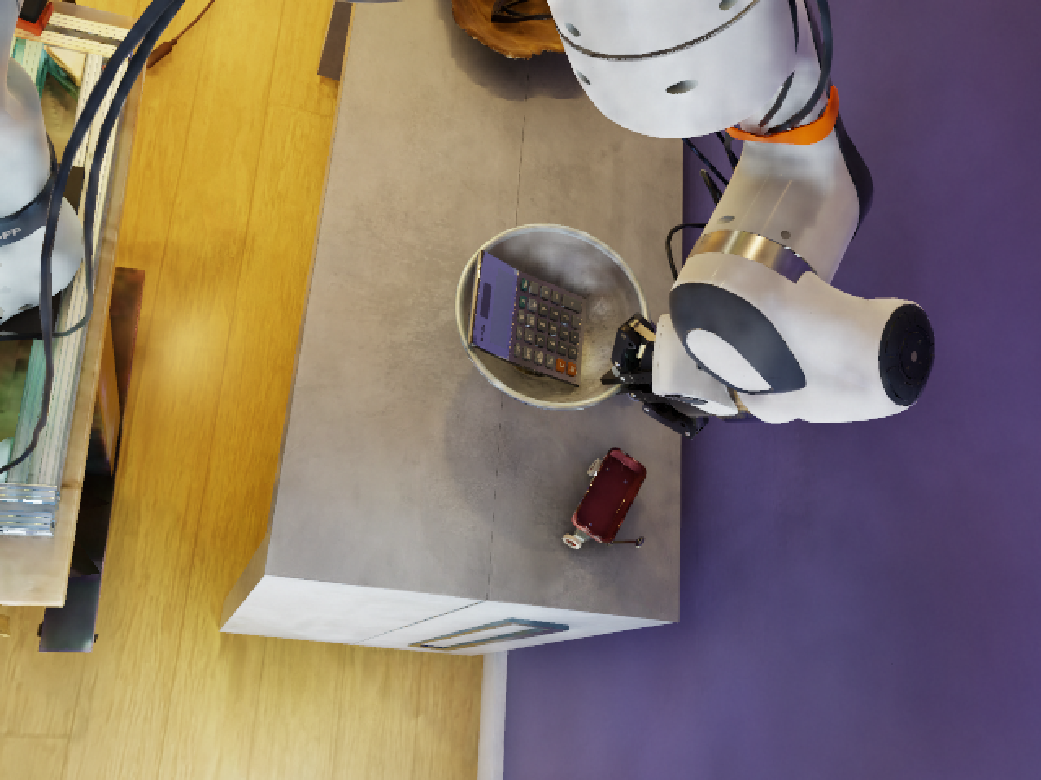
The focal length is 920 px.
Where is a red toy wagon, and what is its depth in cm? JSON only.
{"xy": [625, 473], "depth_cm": 101.1}
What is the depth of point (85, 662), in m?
1.461
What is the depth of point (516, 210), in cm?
109.7
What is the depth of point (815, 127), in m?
0.582
